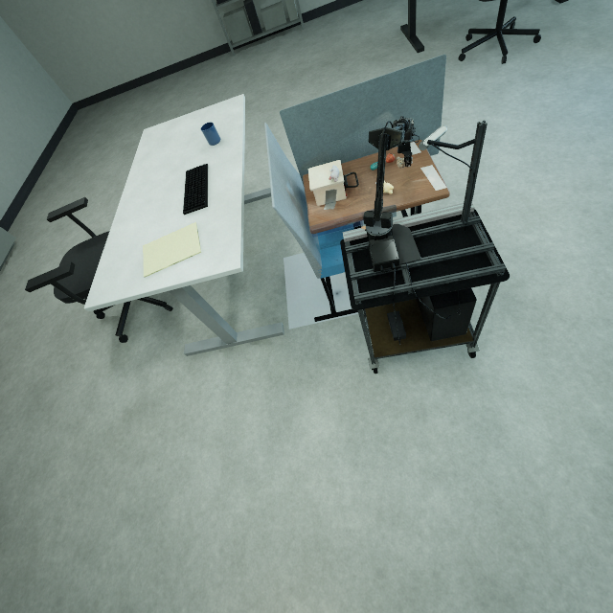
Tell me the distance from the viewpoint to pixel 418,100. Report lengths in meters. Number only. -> 1.39
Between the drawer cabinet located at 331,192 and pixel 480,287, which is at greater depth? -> pixel 480,287
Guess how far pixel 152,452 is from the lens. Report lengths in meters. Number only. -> 1.78
